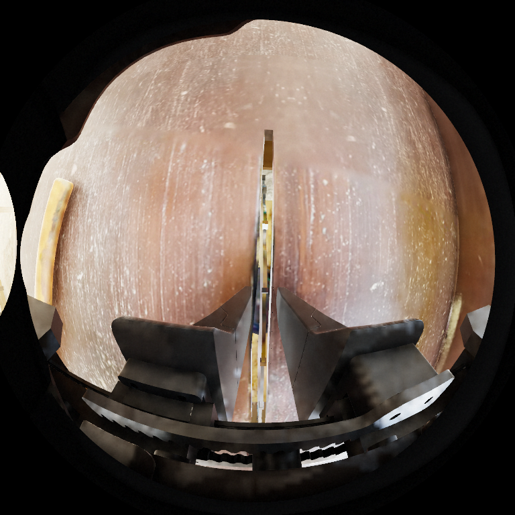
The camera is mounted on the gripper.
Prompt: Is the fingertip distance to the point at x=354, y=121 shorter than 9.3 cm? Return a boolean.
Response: false

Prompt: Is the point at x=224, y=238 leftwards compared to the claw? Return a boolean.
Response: true

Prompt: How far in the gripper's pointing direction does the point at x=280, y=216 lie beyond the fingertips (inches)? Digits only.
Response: 1

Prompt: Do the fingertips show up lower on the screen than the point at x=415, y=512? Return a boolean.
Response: false

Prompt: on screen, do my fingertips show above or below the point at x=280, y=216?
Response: below

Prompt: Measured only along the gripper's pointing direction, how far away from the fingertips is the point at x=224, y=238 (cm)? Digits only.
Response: 2

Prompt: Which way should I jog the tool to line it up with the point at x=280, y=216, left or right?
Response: right

